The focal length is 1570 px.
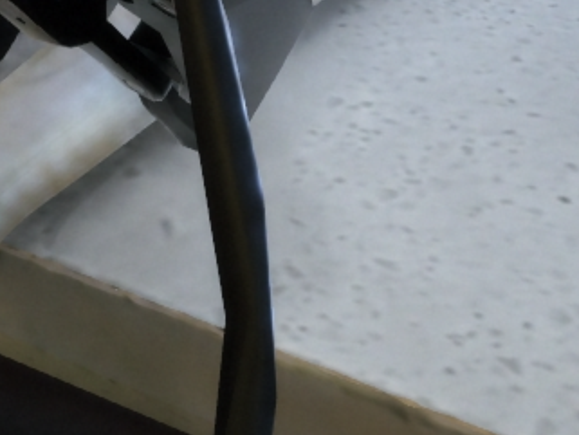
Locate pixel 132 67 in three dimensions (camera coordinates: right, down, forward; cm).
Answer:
(-2.9, -2.8, 29.0)

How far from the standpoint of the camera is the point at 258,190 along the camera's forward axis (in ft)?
0.521

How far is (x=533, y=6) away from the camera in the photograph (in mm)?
414

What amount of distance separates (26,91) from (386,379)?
0.095 metres

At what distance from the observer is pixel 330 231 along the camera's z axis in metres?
0.340

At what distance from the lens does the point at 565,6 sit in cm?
41.5

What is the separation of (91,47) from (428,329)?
0.291 feet

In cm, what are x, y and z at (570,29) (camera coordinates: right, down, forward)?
(7.0, -4.7, 40.6)

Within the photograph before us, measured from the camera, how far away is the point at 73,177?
332 mm

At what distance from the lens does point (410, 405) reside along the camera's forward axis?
30.2cm

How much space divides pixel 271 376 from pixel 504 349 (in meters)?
0.166

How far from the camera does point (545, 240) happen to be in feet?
1.119

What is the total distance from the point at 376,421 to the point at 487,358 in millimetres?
25

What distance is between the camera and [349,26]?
404mm

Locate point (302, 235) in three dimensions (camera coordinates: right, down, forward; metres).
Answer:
(0.003, 0.004, 0.339)

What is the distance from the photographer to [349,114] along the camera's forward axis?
1.227ft
